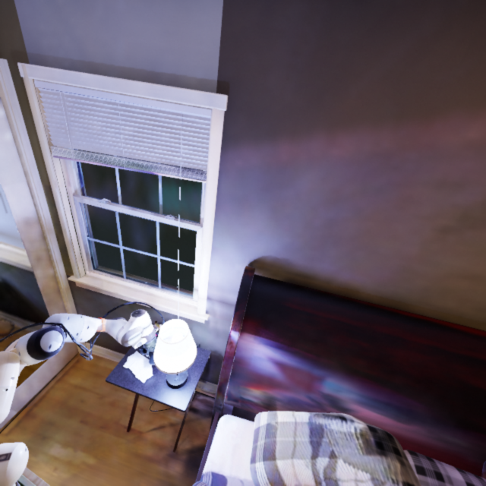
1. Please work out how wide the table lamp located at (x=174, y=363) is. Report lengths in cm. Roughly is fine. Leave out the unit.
21
